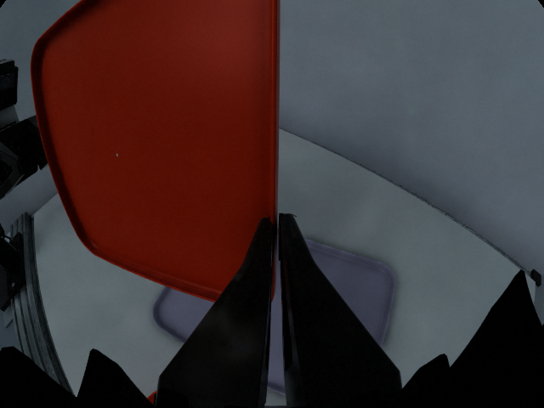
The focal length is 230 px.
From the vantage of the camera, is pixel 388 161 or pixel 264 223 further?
pixel 388 161

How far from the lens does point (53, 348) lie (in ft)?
0.758

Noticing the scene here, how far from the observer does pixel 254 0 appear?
59 mm

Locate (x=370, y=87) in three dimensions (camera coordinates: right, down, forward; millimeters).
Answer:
(187, -223, 375)

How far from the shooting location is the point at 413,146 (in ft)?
1.265

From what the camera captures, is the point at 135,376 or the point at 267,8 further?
the point at 135,376

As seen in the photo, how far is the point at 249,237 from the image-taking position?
11.4 cm

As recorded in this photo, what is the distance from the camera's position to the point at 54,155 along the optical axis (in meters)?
0.128

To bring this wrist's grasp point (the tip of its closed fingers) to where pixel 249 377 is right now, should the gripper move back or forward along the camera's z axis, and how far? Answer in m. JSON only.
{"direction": "back", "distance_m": 0.068}

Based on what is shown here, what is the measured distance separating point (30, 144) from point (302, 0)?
0.518m

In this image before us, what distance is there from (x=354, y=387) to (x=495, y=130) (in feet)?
1.449

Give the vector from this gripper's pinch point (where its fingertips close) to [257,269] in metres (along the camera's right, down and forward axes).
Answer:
(-0.006, 0.009, -0.037)

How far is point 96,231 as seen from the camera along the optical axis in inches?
6.32

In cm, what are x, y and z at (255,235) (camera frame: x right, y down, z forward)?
(-0.6, 1.1, 8.4)

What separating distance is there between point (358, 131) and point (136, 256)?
0.466m

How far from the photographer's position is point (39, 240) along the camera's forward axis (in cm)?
36.9

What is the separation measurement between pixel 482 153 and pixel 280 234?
428 millimetres

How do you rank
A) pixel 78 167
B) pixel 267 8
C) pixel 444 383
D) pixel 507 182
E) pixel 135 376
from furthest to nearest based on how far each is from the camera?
pixel 507 182 → pixel 135 376 → pixel 78 167 → pixel 267 8 → pixel 444 383

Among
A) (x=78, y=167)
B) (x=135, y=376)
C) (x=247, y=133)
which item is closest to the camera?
(x=247, y=133)

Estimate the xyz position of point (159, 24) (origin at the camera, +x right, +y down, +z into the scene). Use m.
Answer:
(-0.048, -0.076, 0.068)

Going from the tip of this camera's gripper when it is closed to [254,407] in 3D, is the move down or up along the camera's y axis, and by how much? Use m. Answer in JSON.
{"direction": "down", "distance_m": 0.024}

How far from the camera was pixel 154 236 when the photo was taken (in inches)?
5.35

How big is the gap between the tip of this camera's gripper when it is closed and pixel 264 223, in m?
0.011

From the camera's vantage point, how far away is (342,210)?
398mm

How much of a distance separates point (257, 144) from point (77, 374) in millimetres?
438

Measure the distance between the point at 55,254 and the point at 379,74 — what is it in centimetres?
76.5

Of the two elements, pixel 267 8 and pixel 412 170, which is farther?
pixel 412 170
